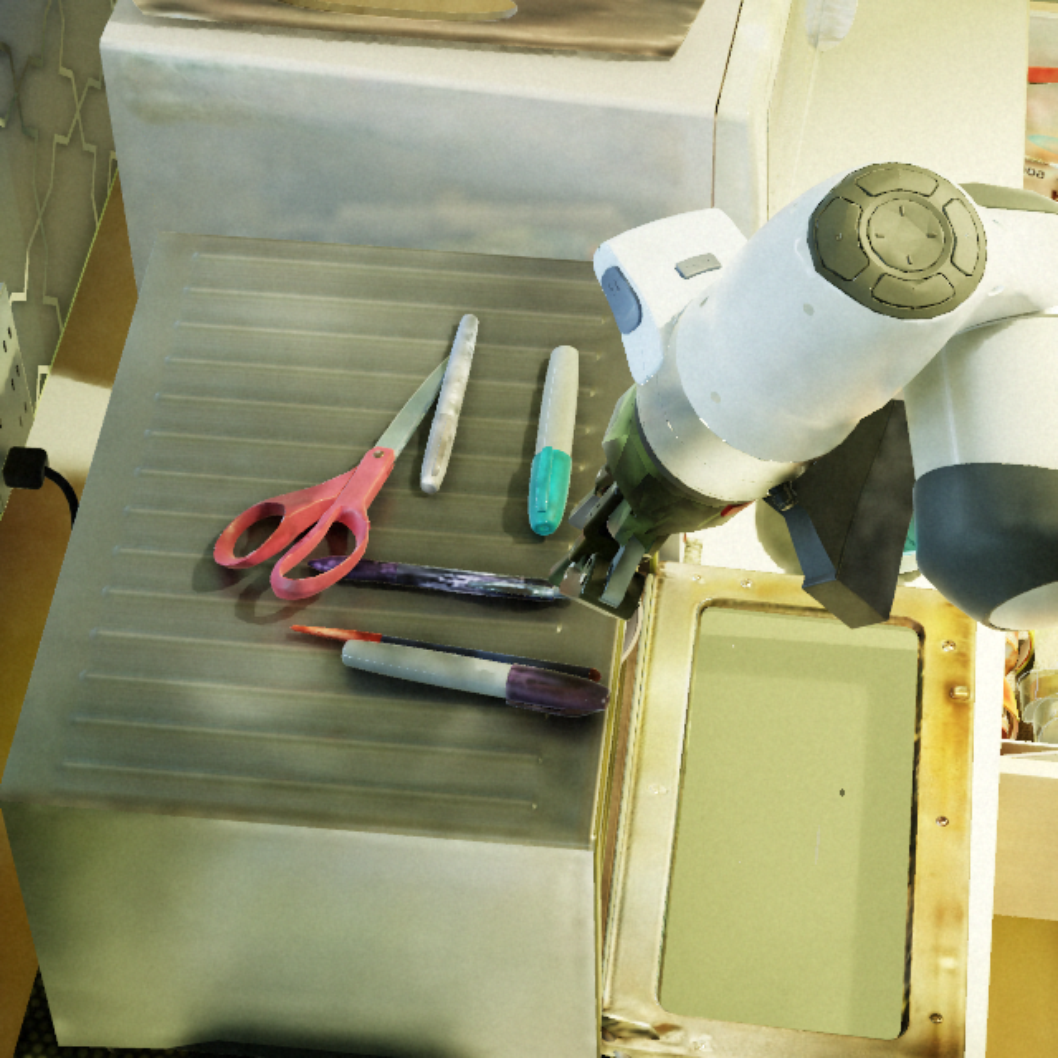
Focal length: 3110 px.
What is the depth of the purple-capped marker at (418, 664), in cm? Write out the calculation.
True size ~ 8.6 cm
Opposite edges: (342, 651), (505, 680)
Apparent size = sqrt((505 - 342)**2 + (680 - 651)**2) = 166 px
Depth = focal length * true size / apparent size = 3110 * 8.6 / 166 = 161.1 cm
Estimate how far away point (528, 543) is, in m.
1.643
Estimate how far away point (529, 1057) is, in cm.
166.0
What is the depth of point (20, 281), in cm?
200.5
